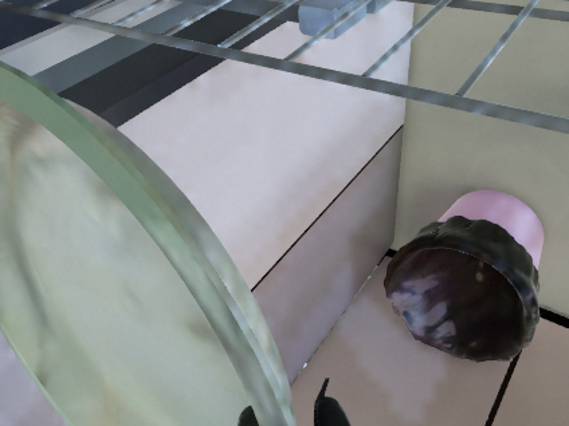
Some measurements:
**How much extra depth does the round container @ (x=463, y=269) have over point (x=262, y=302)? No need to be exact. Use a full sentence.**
The distance from the camera to the round container @ (x=463, y=269) minus the distance to point (x=262, y=302) comes out to 28 centimeters.

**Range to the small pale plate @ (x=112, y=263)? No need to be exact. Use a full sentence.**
As far as I can tell, the small pale plate @ (x=112, y=263) is 12 centimeters from the camera.

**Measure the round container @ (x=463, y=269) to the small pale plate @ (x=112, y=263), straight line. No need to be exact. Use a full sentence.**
Between the round container @ (x=463, y=269) and the small pale plate @ (x=112, y=263), the distance is 95 centimeters.

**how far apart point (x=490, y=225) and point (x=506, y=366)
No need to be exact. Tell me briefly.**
Straight-line distance, point (x=490, y=225) to point (x=506, y=366): 26 centimeters.

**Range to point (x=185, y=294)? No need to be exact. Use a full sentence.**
Point (x=185, y=294) has a depth from the camera of 11 centimeters.

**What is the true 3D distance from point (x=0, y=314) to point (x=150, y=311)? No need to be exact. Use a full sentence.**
The distance from point (x=0, y=314) to point (x=150, y=311) is 7 centimeters.

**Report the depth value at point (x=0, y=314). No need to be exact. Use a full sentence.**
Along the camera's viewing axis, point (x=0, y=314) is 16 centimeters out.

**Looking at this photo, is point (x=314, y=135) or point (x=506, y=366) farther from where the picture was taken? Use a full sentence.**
For point (x=314, y=135) versus point (x=506, y=366), the deeper object is point (x=506, y=366).

